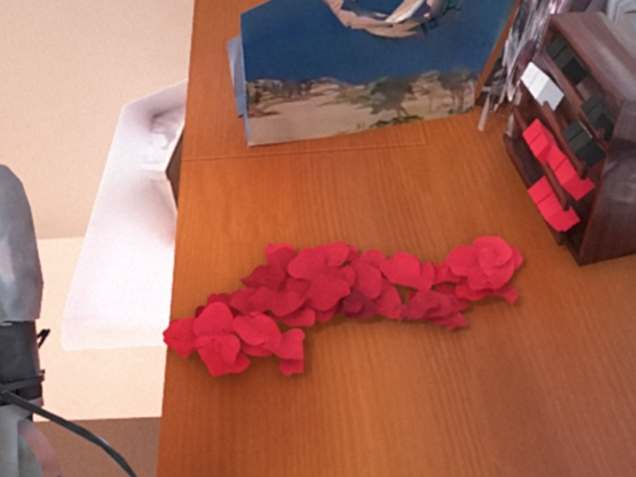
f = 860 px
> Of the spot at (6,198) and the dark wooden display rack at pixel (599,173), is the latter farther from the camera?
yep
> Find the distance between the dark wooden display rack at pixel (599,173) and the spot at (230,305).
399 mm
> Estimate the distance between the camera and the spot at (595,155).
830 mm
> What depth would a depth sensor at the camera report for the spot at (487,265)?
865 mm
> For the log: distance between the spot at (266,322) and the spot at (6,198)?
387 mm
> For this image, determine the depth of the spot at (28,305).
458 mm
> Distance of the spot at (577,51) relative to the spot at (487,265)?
222 mm
